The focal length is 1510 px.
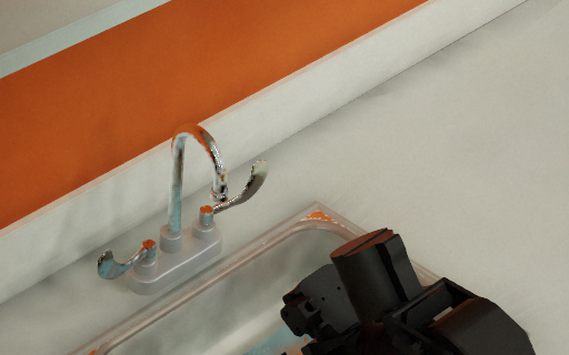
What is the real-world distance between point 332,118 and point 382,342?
3.379ft

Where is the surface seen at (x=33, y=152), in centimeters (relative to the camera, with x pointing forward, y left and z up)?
(180.3, 30.0, 3.0)

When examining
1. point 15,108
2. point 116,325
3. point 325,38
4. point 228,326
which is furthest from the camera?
point 325,38

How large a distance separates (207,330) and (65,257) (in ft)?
0.692

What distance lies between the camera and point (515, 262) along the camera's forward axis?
202.0 centimetres

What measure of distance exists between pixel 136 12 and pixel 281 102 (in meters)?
0.651

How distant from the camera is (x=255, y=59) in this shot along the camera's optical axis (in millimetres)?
2062

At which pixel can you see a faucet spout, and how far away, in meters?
(176, 188), 1.874 meters

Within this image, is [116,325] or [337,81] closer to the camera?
[116,325]

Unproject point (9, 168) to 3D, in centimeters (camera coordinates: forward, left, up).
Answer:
(178.3, 32.6, 1.1)

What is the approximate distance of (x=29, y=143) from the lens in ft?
5.871

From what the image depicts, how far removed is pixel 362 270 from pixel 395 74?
1.160m

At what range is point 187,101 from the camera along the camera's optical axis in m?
1.990

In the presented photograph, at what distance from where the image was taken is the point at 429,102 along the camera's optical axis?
7.566 ft

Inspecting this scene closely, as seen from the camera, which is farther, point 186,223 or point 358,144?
point 358,144

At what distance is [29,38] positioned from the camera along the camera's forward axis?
1420mm

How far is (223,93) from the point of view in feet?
6.710

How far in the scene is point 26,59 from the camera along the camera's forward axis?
1.421 m

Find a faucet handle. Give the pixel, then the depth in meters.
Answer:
(103, 270), 1.805 meters
